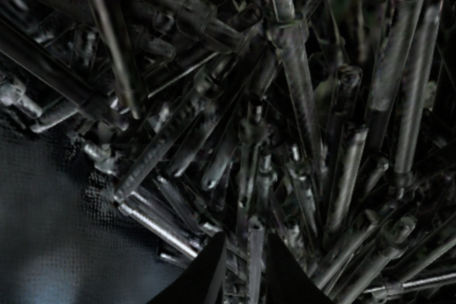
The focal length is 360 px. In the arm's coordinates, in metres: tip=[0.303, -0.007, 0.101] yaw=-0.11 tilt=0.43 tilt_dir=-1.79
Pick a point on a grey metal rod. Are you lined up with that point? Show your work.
Grey metal rod: pixel (255, 232)
Spot straight below the gripper: (251, 195)
Error right in the picture ≈ 0.002 m
Error up in the picture ≈ -0.006 m
Picture right, in the arm's axes = (cos(yaw), sin(yaw)) = (cos(-0.11), sin(-0.11)) = (0.994, -0.110)
Picture up, in the arm's axes = (-sin(yaw), cos(yaw)) = (0.110, 0.994)
Move = error right * picture right + error up * picture up = 0.002 * (0.994, -0.110) + (-0.006) * (0.110, 0.994) = (0.001, -0.006) m
New position = tip + move = (0.303, -0.007) + (0.001, -0.006) = (0.304, -0.013) m
Length of the move = sqrt(0.001^2 + (-0.006)^2) = 0.006 m
Lined up (within 0.02 m)? 0.006 < 0.02, so yes
